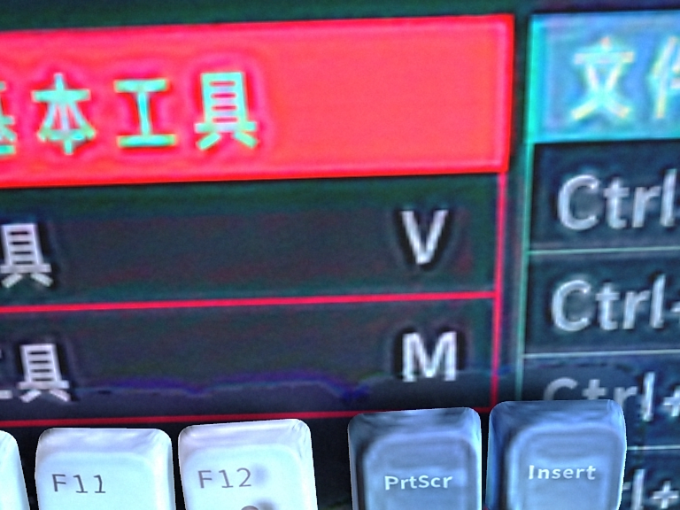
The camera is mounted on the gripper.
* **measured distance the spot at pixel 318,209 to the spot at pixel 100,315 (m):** 0.03
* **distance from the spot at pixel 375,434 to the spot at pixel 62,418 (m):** 0.04
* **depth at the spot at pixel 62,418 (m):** 0.10
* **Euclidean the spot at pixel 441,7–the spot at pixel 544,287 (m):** 0.04
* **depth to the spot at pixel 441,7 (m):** 0.09
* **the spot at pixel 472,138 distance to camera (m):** 0.09
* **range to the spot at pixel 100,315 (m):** 0.10
